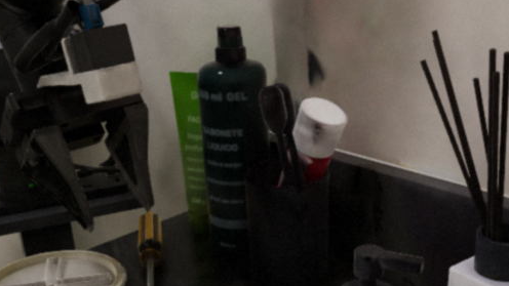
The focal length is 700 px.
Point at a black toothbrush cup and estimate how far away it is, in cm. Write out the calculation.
Position in the image: (303, 236)
Edges: (248, 223), (328, 223)
Apparent span = 328 - 248 = 80 px
True span ≈ 6.3 cm
Distance = focal length * true span / apparent span = 700 * 6.3 / 80 = 55.1 cm
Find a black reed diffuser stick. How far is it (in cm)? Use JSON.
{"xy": [493, 52], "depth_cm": 32.9}
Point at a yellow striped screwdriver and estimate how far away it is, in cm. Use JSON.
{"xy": [150, 242], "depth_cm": 60.0}
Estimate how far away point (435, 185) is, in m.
0.509
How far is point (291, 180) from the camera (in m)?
0.518
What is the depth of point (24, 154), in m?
0.519
